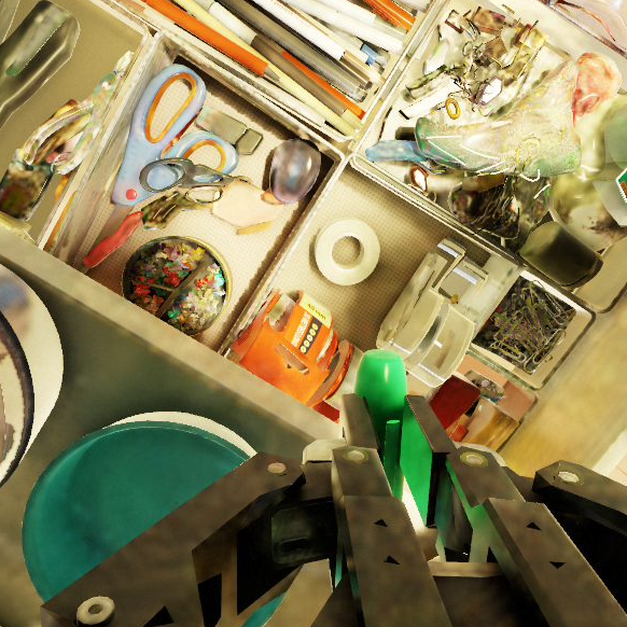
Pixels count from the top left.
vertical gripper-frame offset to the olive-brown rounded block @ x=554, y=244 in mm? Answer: 28 millimeters up
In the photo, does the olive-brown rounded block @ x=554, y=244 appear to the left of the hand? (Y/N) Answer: N
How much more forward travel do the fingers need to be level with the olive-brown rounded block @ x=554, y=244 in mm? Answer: ~231 millimeters
